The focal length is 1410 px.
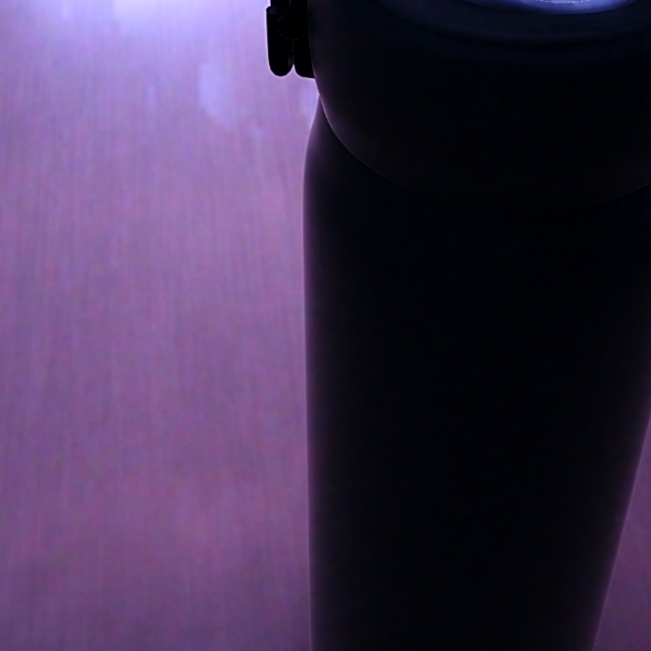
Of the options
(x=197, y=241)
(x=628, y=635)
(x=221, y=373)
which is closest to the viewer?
(x=628, y=635)

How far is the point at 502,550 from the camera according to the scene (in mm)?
255

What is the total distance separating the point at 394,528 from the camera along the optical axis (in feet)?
0.846

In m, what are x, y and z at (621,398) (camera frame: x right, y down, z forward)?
(0.050, 0.012, 0.237)

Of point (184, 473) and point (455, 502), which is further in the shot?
point (184, 473)

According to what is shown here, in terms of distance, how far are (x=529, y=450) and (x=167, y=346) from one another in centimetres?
21.7

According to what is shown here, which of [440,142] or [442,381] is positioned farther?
[442,381]

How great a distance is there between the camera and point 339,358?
24.0 centimetres

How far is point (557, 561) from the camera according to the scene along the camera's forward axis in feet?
0.861

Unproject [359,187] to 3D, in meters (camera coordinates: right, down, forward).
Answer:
(0.005, -0.021, 0.214)

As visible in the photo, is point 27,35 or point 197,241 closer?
point 197,241

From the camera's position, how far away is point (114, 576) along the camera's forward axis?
14.73 inches

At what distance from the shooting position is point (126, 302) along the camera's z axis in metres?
0.450

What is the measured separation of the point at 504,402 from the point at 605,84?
0.060m

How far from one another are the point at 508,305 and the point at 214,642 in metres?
0.179

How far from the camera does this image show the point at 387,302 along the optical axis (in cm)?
22.0

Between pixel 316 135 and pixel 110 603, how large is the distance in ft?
0.603

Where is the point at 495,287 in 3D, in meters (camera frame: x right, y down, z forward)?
(0.026, -0.006, 0.211)

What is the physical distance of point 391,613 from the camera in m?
0.276

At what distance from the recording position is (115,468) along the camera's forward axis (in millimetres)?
401

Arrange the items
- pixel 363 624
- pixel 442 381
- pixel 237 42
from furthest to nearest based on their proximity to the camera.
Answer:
pixel 237 42
pixel 363 624
pixel 442 381

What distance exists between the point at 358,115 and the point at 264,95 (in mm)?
334

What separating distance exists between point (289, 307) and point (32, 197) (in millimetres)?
106
